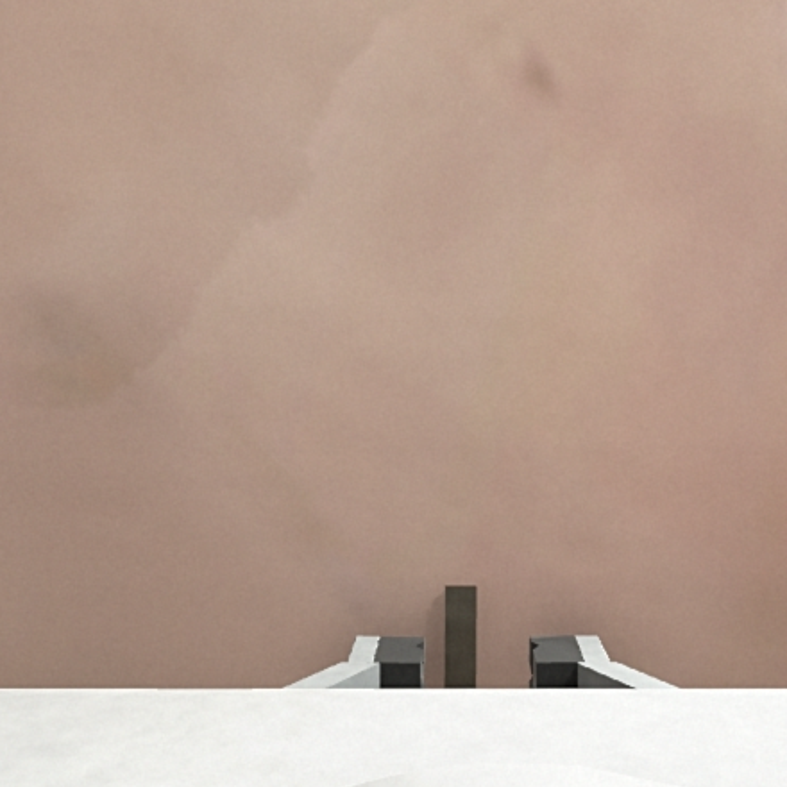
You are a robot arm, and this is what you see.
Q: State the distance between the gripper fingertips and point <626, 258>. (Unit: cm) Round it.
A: 10 centimetres
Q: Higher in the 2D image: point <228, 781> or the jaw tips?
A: the jaw tips
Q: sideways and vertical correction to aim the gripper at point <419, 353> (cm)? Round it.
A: 1 centimetre left, 7 centimetres up
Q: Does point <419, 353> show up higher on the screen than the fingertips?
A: yes
